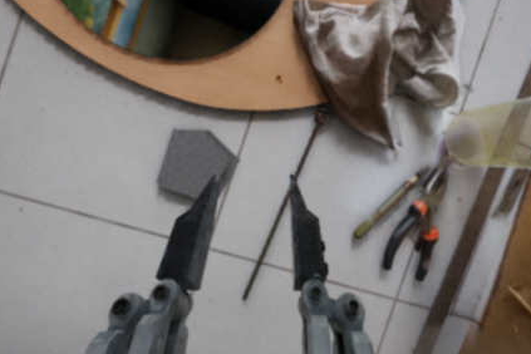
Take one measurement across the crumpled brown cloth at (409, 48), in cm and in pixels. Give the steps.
True span ≈ 21.3 cm
Edge pixels: (320, 84), (463, 27)
Span in the image = √((463 - 320)² + (84 - 27)²) = 154 px
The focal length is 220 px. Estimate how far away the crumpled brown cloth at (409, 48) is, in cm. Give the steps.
Distance = focal length · true span / span in the image = 220 · 21.3 / 154 = 30.4 cm
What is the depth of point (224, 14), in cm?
28.9
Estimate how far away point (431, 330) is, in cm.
35.5
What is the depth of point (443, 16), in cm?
29.5
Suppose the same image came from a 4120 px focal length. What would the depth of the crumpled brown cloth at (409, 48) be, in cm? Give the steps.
Distance = focal length · true span / span in the image = 4120 · 21.3 / 154 = 569.8 cm
